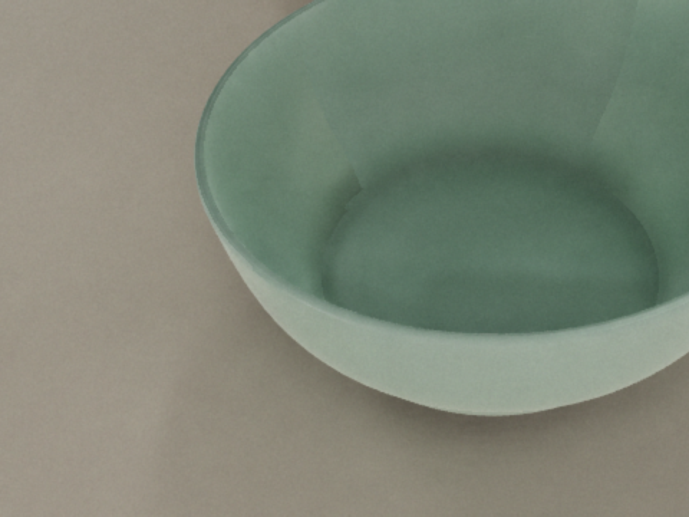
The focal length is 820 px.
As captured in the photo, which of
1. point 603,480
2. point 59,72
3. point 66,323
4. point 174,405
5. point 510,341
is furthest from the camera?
point 59,72

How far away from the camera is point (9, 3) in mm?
370

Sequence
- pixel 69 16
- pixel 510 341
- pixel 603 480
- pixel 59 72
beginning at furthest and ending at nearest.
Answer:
pixel 69 16
pixel 59 72
pixel 603 480
pixel 510 341

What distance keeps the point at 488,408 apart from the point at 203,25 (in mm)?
232

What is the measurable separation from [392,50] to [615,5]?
0.060 metres

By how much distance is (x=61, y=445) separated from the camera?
0.206 m

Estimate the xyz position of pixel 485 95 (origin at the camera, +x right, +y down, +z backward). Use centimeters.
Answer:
(4.1, -4.8, -24.1)

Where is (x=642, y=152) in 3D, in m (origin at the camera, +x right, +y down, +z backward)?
(0.079, -0.028, -0.221)

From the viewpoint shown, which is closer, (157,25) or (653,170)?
(653,170)

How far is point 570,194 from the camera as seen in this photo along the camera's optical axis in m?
0.235

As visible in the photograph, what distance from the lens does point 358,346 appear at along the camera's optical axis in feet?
0.493

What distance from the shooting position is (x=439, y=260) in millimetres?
227

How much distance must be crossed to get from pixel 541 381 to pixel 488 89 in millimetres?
118

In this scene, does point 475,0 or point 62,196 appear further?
point 62,196

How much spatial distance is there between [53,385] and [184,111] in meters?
0.119

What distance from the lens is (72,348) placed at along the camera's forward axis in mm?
228

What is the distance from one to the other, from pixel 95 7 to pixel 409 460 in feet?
0.853

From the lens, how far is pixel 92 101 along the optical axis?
0.309 meters

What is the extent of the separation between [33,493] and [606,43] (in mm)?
188

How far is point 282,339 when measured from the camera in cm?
22.1

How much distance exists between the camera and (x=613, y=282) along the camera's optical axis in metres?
0.213

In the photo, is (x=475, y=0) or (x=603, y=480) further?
(x=475, y=0)

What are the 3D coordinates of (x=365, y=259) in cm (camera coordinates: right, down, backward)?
(0.6, 0.0, -22.8)
